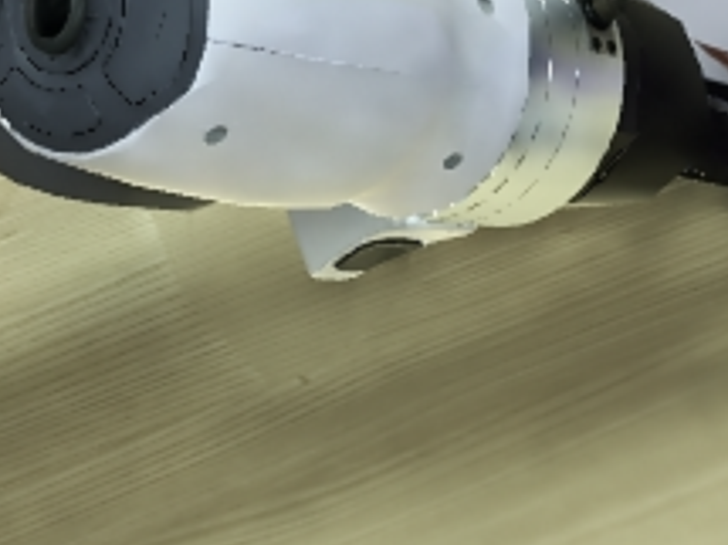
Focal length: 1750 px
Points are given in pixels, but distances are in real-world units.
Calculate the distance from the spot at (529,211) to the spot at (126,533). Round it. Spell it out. Twenty-four centimetres.
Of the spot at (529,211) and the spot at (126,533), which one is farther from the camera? The spot at (126,533).
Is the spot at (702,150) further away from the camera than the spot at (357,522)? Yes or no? No.
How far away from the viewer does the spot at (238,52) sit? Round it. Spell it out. Forty-one centimetres.
